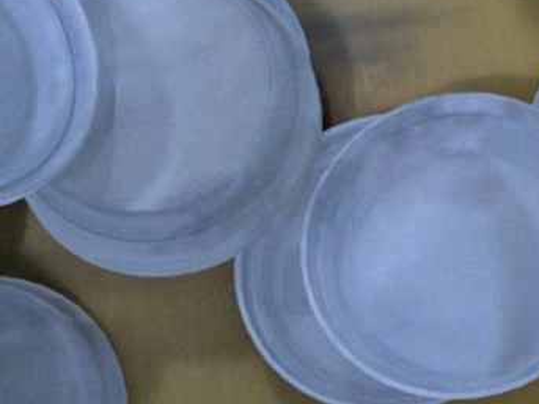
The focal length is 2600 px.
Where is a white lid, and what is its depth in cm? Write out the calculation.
Pixel: (450, 305)
Opposite edges: (394, 110), (529, 381)
Size in the image = √((529 − 394)² + (381 − 110)²) = 303 px
Real size ≈ 8.3 cm
Depth = focal length × real size / size in the image = 2600 × 8.3 / 303 = 71.2 cm
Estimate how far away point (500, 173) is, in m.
0.707
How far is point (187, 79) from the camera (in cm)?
69.3
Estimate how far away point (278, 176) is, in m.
0.691
